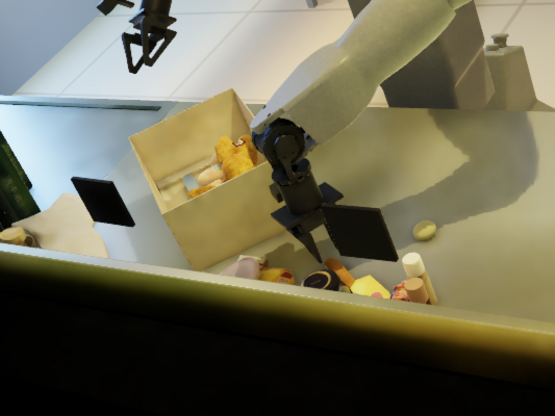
i need the depth for the green pump bottle seen at (1,167)
(A) 7.2 feet
(B) 14.0 feet
(C) 27.2 feet
(D) 3.7 feet
A
How far from the camera would you say the point at (142,177) is?
(A) 4.1 feet
(B) 7.5 feet
B
Which lies at the greater depth: the point at (411,172) or the point at (282,311)?
(A) the point at (411,172)
(B) the point at (282,311)
A
Camera-to-point at (434,171) range?
(A) 9.3 feet
(B) 4.5 feet
(C) 6.5 feet
C
Which would the camera see as farther away: the point at (96,184) or the point at (393,129)?
(A) the point at (393,129)
(B) the point at (96,184)
A
What is the distance between the camera and the point at (54,374)?
(A) 7.7 feet
(B) 3.9 feet
A
need distance the green pump bottle seen at (1,167) to the point at (142,177)
(A) 0.5 feet
(B) 1.7 feet
(C) 0.9 feet
C
Next, the distance between the point at (393,129) and the point at (434,171).
(A) 0.4 feet
(B) 1.0 feet
(C) 0.6 feet
C
